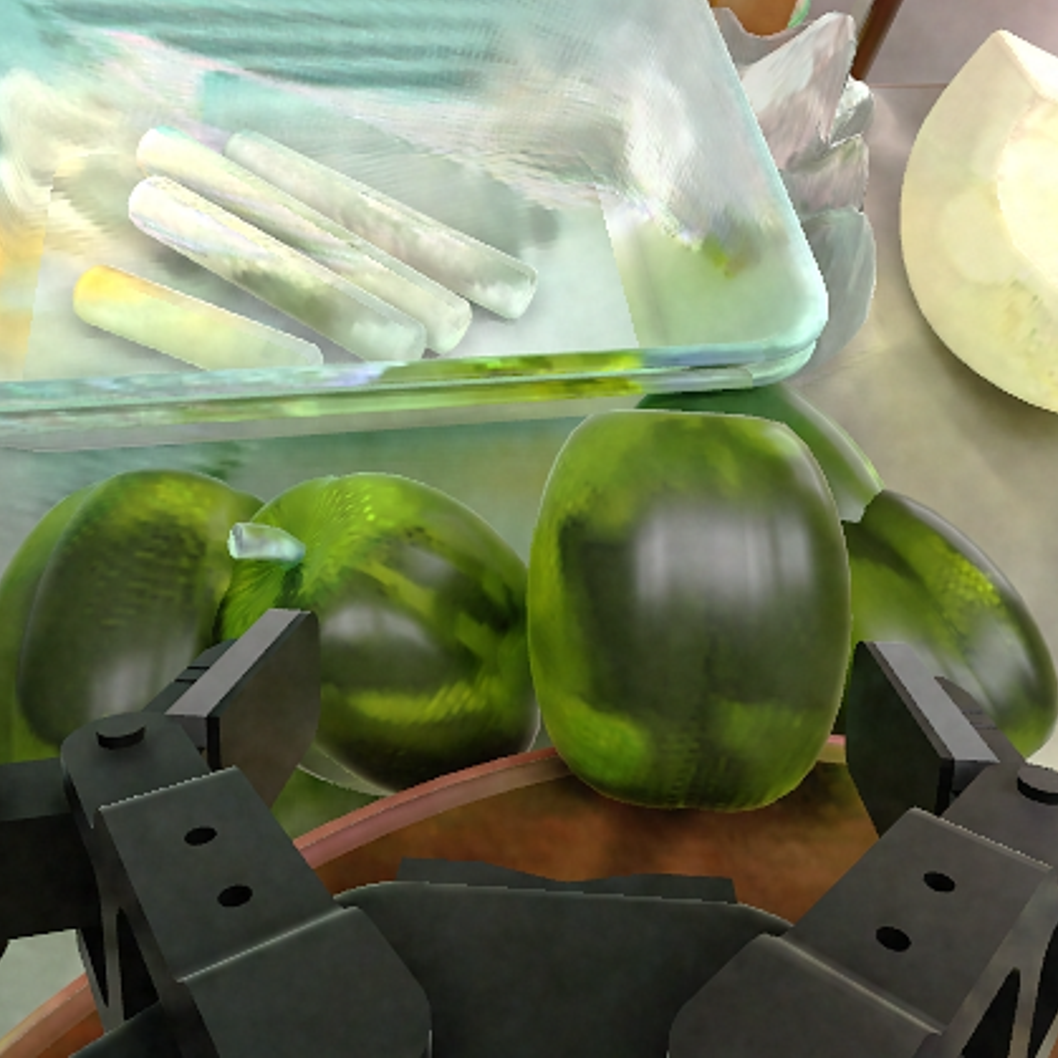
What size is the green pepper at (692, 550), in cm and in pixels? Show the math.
True size ~ 9.5 cm
Edges: (676, 807), (702, 411)
Size in the image = sqrt((702 - 676)**2 + (807 - 411)**2) = 397 px
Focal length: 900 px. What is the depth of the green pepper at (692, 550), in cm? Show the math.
Distance = focal length * true size / size in the image = 900 * 9.5 / 397 = 21.5 cm
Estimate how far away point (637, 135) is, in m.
0.420
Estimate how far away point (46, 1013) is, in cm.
18.9
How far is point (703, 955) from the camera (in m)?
0.073
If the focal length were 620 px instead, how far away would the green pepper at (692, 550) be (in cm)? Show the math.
Distance = focal length * true size / size in the image = 620 * 9.5 / 397 = 14.8 cm
